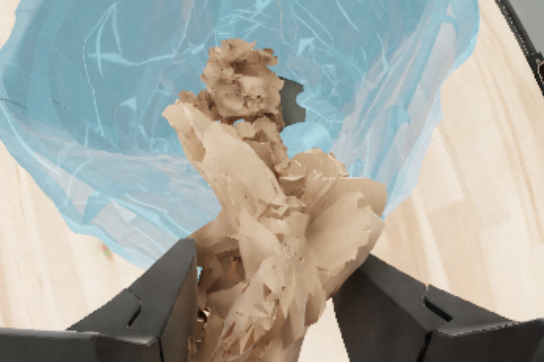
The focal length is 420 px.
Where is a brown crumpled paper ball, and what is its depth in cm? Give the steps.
Pixel: (232, 85)
Opposite edges: (200, 75), (278, 78)
Apparent span = √((278 - 200)² + (78 - 75)²) = 78 px
Real span ≈ 6.9 cm
Distance = focal length × real span / apparent span = 420 × 6.9 / 78 = 37.2 cm
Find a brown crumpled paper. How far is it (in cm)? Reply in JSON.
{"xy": [300, 264], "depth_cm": 7.2}
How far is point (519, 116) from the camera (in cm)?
36.0
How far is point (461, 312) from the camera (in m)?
0.064
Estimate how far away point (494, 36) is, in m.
0.372
